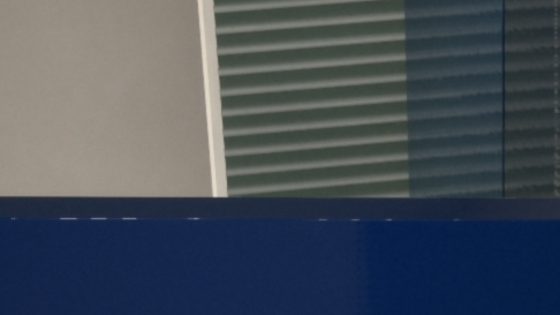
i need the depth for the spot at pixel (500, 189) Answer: 4.1 ft
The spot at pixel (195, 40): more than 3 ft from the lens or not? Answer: yes
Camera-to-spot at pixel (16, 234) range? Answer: 2.6 ft
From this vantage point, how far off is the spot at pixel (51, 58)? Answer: 7.5 ft
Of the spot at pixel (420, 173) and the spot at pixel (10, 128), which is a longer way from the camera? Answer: the spot at pixel (10, 128)
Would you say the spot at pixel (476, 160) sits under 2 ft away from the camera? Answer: no
